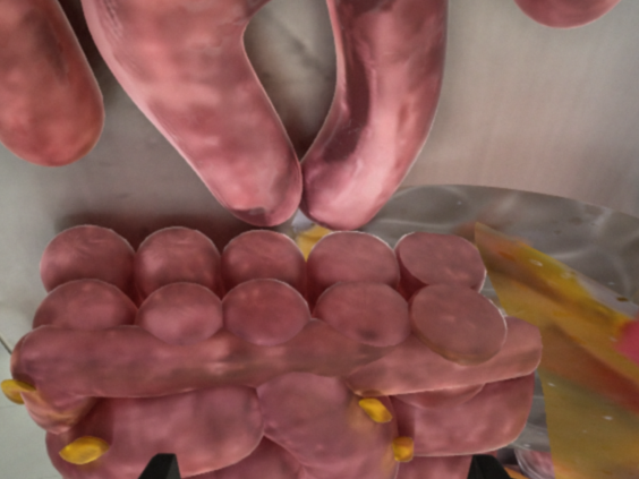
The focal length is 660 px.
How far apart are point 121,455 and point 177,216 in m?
0.10

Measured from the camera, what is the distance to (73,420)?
0.805 feet

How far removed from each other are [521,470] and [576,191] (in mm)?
341

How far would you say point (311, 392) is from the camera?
249mm

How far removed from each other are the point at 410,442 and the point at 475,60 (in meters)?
0.15

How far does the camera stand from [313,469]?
268mm

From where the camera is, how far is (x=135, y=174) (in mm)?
260

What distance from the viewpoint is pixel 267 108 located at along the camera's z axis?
0.22m

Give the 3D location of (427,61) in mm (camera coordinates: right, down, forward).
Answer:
(33, -54, 202)

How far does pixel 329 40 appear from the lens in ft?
0.73

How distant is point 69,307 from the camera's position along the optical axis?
240 mm

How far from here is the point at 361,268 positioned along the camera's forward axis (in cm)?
27.9

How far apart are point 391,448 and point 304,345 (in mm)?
62

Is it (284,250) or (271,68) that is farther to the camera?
(284,250)

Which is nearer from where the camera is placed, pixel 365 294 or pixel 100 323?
pixel 100 323

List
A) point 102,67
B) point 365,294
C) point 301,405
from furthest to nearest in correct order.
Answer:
1. point 365,294
2. point 301,405
3. point 102,67

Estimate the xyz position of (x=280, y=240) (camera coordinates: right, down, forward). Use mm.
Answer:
(-17, 0, 282)

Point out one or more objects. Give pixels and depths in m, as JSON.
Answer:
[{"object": "pink sausage", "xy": [163, 19], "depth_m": 0.174}]
